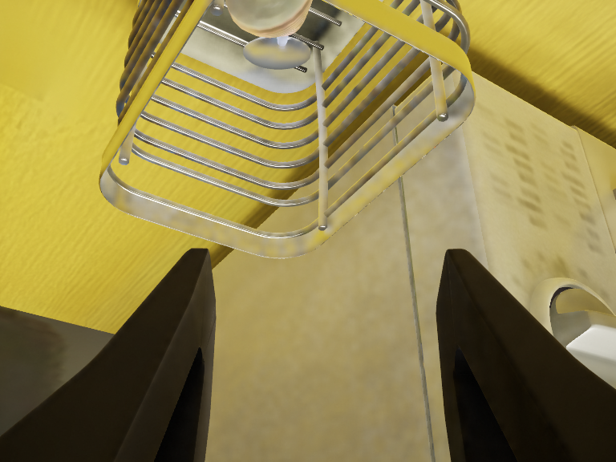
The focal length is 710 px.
Of the two, the spot at pixel (501, 277) and the spot at pixel (88, 370), the one nearest the camera is the spot at pixel (88, 370).
In the real scene, the spot at pixel (88, 370) and the silver wire utensil basket located at (156, 22) are separated by 16.0 cm, point to point.
From the viewpoint of this photo, the silver wire utensil basket located at (156, 22) is 21.2 cm away.
Measured from the camera, the closer of the spot at pixel (532, 162) and the spot at pixel (521, 394) is the spot at pixel (521, 394).
